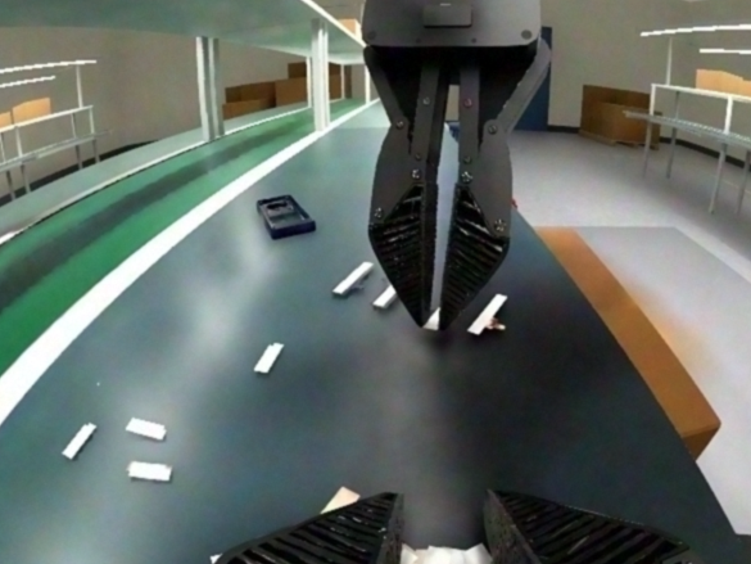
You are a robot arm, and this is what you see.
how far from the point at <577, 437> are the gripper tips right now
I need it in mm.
80 millimeters
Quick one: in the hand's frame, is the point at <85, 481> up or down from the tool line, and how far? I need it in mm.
31 millimeters down
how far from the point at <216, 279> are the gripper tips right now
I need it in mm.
239 millimeters
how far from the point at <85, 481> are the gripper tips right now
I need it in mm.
152 millimeters
